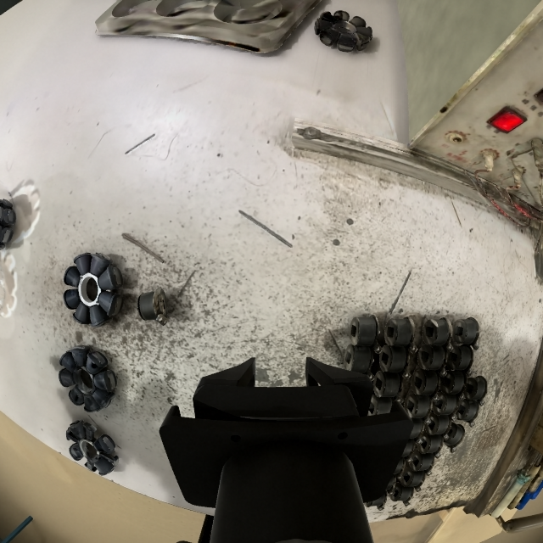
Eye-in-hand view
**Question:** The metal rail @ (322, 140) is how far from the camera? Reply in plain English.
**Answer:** The camera depth at the metal rail @ (322, 140) is 27.0 centimetres.

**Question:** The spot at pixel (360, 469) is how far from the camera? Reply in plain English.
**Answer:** The camera depth at the spot at pixel (360, 469) is 9.0 centimetres.

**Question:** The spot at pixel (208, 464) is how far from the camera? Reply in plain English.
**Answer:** The camera depth at the spot at pixel (208, 464) is 8.9 centimetres.

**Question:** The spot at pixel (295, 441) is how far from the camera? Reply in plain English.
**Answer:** The camera depth at the spot at pixel (295, 441) is 8.4 centimetres.

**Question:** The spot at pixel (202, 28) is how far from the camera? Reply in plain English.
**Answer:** The camera depth at the spot at pixel (202, 28) is 26.0 centimetres.

